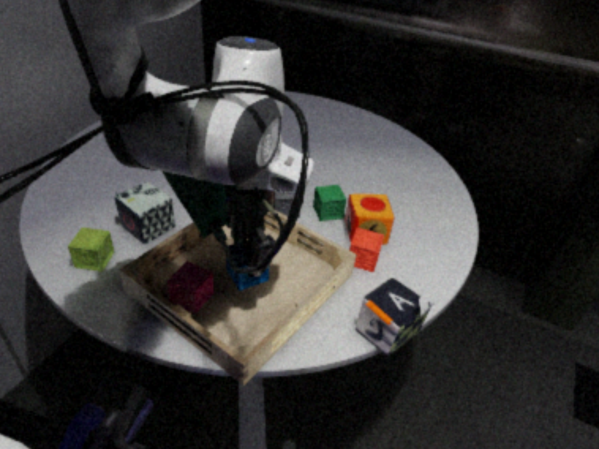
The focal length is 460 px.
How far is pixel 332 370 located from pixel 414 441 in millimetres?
324

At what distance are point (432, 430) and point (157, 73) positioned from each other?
4.662 feet

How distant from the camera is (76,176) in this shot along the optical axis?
103.5cm

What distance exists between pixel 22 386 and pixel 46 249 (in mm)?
811

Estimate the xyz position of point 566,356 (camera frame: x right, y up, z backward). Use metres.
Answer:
(0.952, -0.470, -1.676)

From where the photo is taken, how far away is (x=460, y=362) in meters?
1.616

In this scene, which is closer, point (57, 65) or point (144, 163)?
point (144, 163)

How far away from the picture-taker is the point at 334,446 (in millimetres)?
1354

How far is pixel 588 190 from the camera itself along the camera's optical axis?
1.506 metres

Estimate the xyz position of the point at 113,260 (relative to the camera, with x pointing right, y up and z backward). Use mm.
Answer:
(-347, -66, -847)

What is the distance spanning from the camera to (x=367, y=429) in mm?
1404

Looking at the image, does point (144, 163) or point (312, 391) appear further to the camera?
point (312, 391)

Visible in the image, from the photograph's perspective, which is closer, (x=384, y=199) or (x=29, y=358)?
(x=384, y=199)

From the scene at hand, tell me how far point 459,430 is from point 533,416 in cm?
26.0

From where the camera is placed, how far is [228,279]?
2.717 feet

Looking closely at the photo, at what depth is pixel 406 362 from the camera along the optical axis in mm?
1596

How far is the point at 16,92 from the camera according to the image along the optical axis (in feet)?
3.528
